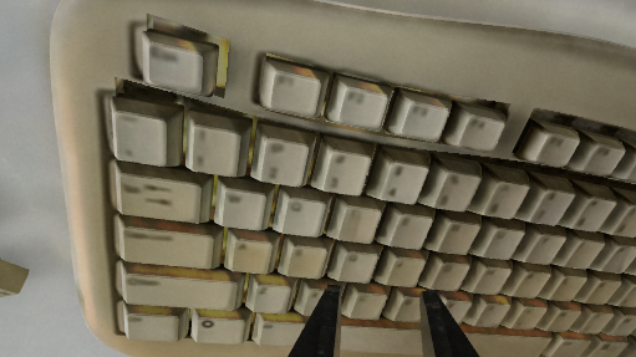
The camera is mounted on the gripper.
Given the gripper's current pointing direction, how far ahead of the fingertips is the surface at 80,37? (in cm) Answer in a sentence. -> Along where the gripper points, the separation between its tips and the surface at 80,37 is 2.9 cm.
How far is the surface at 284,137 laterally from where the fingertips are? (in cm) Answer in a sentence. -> Centering the tool tip on the surface at 284,137 calls for a sideways translation of 2.7 cm left.
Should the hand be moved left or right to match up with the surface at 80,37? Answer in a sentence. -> In this image, the surface at 80,37 sits on the gripper's left.
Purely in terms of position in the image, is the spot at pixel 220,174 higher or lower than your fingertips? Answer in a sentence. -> In the image, the spot at pixel 220,174 appears higher than the fingertips.
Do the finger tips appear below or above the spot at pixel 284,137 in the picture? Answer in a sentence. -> The finger tips appear below the spot at pixel 284,137 in the picture.
